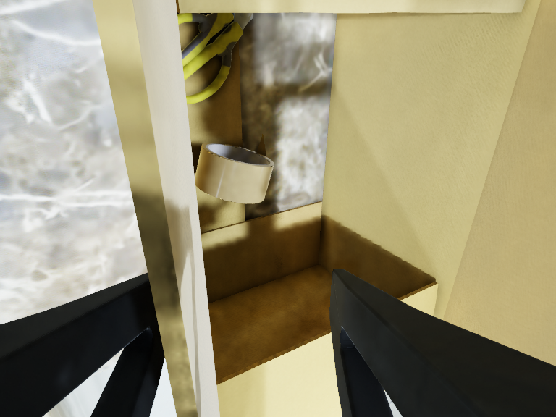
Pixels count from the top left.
[request] what is distance of point (337, 313) to the camera
Give it in cm.
[reply] 8.0 centimetres
[request] What's the z-distance of the tan packing tape roll at (218, 165) from the camera, in cm?
[reply] 40.6 centimetres
[request] How far into the scene is point (75, 200), counting from the camera, in cm?
[reply] 42.3 centimetres
[request] How far is the tan packing tape roll at (218, 165) from point (451, 45), in cm?
[reply] 26.6 centimetres
[request] Compared to point (367, 293), how much farther from the lens is point (279, 232), in cm?
[reply] 52.3 centimetres
[request] Is point (451, 45) at less than 17 centimetres from the camera? Write 1 for yes and 0 for no.
[reply] 0
[request] Calculate the distance from point (200, 41) to point (474, 253). Give it in cm.
[reply] 37.3 centimetres
[request] Give me the depth of point (200, 41). Give it in cm.
[reply] 40.0 centimetres
